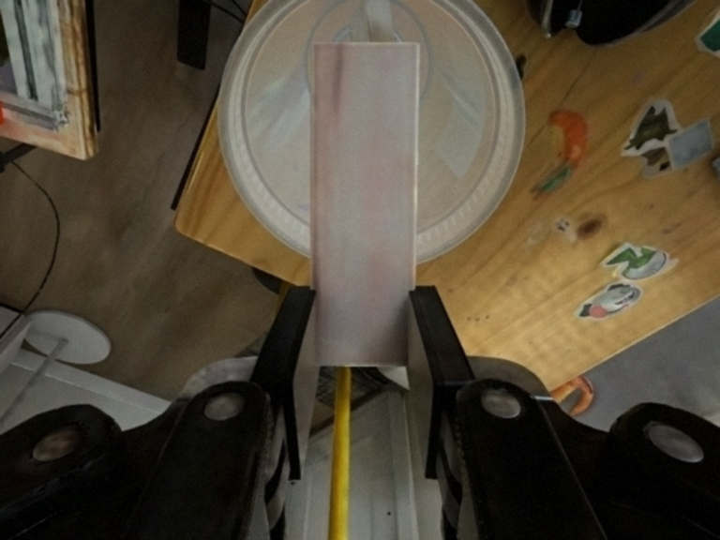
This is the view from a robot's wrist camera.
Input: closer to camera: the spot at pixel x=115, y=139 or the wooden block at pixel x=352, y=121?
[A] the wooden block at pixel x=352, y=121
[B] the spot at pixel x=115, y=139
Output: [A] the wooden block at pixel x=352, y=121
Input: Give me the depth of the spot at pixel x=660, y=179.
[A] 29.7 centimeters
[B] 61.6 centimeters
[C] 14.4 centimeters
Output: [A] 29.7 centimeters
Input: Camera distance of the spot at pixel x=193, y=157?
[A] 57.1 centimeters
[B] 125.6 centimeters
[C] 84.7 centimeters
Output: [C] 84.7 centimeters
